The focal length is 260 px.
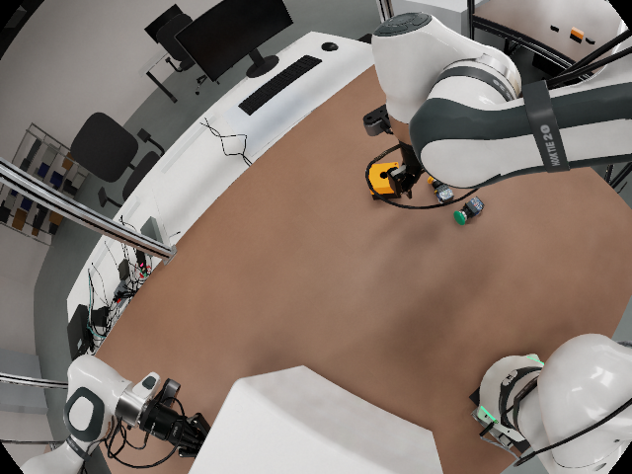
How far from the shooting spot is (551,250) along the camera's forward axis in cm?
46.1

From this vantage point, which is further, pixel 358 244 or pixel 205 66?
pixel 205 66

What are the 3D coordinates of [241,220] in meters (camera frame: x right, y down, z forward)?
(-0.239, -0.052, 0.806)

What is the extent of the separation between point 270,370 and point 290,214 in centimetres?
44.0

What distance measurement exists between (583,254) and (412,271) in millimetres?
498

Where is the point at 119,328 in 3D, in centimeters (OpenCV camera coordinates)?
(-87.1, 40.6, 87.1)

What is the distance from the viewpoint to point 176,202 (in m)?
0.993

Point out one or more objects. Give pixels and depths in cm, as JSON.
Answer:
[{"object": "green push button", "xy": [469, 211], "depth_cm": 54.9}]

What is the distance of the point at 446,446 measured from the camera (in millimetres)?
399

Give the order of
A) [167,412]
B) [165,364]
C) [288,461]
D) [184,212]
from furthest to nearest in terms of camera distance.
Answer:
1. [184,212]
2. [165,364]
3. [167,412]
4. [288,461]

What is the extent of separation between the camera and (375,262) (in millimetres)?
619

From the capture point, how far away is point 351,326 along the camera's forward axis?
585 millimetres

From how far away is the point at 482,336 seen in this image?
470 mm

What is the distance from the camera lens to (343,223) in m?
0.685

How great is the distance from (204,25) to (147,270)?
1.105 metres

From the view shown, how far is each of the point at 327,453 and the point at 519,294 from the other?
20.81 inches

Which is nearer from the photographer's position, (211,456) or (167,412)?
(211,456)

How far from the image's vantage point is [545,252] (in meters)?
0.466
